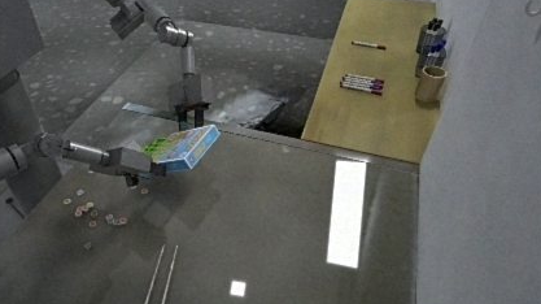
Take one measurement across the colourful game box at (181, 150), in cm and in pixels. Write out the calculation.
Real size ≈ 16.2 cm
Opposite edges: (166, 166), (206, 126)
Size in pixels = √((206 - 166)² + (166 - 126)²) = 57 px
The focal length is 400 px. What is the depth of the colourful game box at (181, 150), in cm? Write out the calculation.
Distance from the camera = focal length · real size / size in pixels = 400 · 16.2 / 57 = 113.7 cm
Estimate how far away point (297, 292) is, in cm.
89.6
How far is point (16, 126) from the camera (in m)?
1.059
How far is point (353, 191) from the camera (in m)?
1.108
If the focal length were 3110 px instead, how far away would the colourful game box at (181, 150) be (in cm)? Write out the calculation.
Distance from the camera = focal length · real size / size in pixels = 3110 · 16.2 / 57 = 883.9 cm
